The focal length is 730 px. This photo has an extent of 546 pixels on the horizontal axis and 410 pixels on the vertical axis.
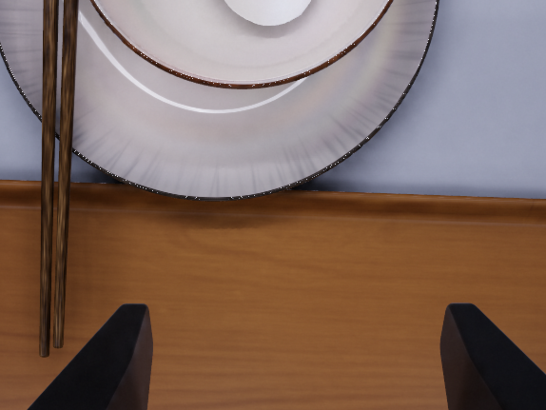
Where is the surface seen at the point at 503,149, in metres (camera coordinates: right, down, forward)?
(0.100, -0.024, 0.320)

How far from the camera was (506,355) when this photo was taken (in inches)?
4.04

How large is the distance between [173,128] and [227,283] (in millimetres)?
70

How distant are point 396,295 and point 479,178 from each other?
0.206 ft

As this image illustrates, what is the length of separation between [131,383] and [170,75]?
0.225 metres

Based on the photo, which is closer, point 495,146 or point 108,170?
point 108,170

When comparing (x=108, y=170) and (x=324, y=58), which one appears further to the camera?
(x=108, y=170)

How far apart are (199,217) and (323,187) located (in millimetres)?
55

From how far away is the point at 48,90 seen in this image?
0.281 meters

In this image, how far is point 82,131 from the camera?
0.294 meters

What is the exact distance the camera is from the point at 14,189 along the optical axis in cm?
30.5

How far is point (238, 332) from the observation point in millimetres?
314

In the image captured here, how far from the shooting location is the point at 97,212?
0.314 m

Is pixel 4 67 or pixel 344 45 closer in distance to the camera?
pixel 344 45

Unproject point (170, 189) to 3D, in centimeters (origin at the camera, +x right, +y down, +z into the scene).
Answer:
(-4.0, -0.6, 28.8)

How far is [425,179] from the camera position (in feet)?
1.047

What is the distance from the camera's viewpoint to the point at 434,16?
28.9 centimetres
